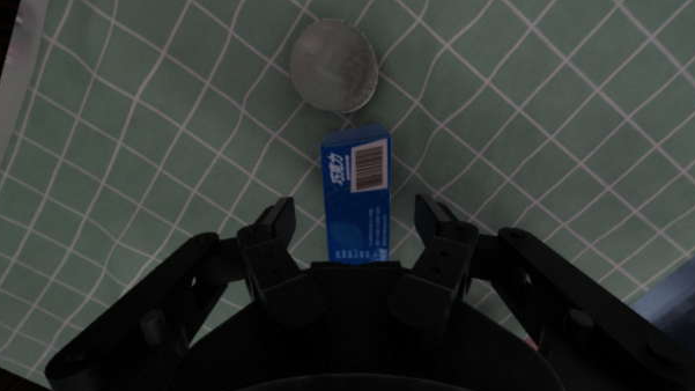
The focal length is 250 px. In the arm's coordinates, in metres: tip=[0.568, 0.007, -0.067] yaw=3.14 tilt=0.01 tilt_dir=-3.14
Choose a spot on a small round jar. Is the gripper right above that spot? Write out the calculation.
Small round jar: pixel (340, 80)
Going straight down, the gripper lands at: (353, 191)
Error right in the image ~ -0.006 m
Error up in the image ~ 0.077 m
Image right, in the arm's axes = (cos(yaw), sin(yaw)) = (cos(3.14), sin(3.14)) = (-1.000, 0.002)
Image up, in the arm's axes = (-sin(yaw), cos(yaw)) = (-0.002, -1.000)
Move = error right * image right + error up * image up = -0.006 * (-1.000, 0.002) + 0.077 * (-0.002, -1.000) = (0.006, -0.077) m
Goal = tip + move = (0.568, 0.007) + (0.006, -0.077) = (0.574, -0.070) m
Length of the move = sqrt(0.006**2 + (-0.077)**2) = 0.077 m
Lined up (within 0.02 m)? 0.077 >= 0.02, so no
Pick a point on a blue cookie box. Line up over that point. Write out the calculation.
Blue cookie box: pixel (345, 199)
Going straight down, the gripper lands at: (353, 191)
Error right in the image ~ -0.006 m
Error up in the image ~ -0.006 m
Image right, in the arm's axes = (cos(yaw), sin(yaw)) = (cos(3.14), sin(3.14)) = (-1.000, 0.002)
Image up, in the arm's axes = (-sin(yaw), cos(yaw)) = (-0.002, -1.000)
Move = error right * image right + error up * image up = -0.006 * (-1.000, 0.002) + (-0.006) * (-0.002, -1.000) = (0.006, 0.006) m
Goal = tip + move = (0.568, 0.007) + (0.006, 0.006) = (0.574, 0.013) m
Length of the move = sqrt(0.006**2 + 0.006**2) = 0.008 m
Lined up already (within 0.02 m)? 0.008 < 0.02, so yes
